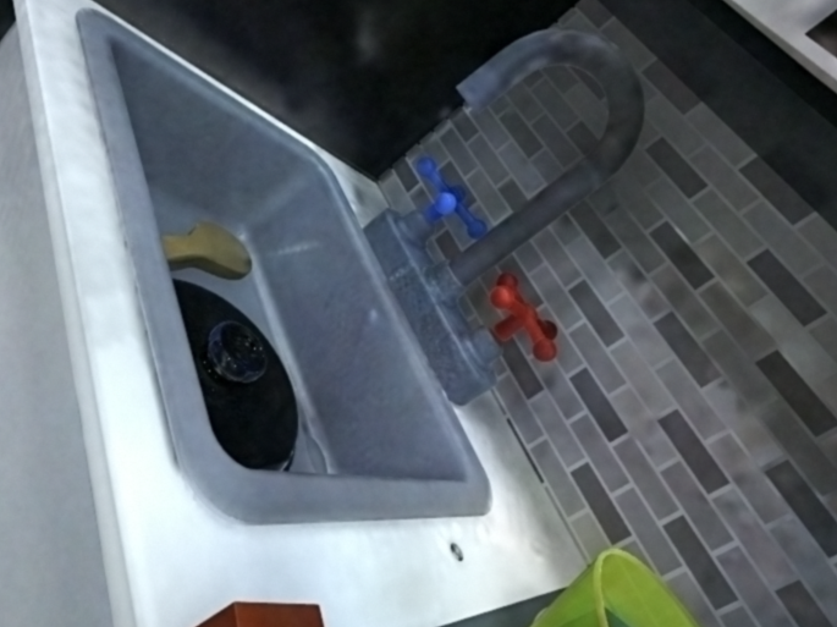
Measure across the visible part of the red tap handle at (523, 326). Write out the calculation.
Real size ≈ 4.6 cm
Endpoints: (493, 289), (551, 360)
Apparent size = √((551 - 493)² + (360 - 289)²) = 92 px
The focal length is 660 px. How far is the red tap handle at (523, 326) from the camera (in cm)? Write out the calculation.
Distance = focal length · real size / apparent size = 660 · 4.6 / 92 = 33.0 cm
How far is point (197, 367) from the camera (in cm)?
29.6
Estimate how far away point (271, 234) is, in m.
0.428
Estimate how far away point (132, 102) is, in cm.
33.8
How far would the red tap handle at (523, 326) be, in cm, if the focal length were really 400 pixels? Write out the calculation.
Distance = focal length · real size / apparent size = 400 · 4.6 / 92 = 20.0 cm
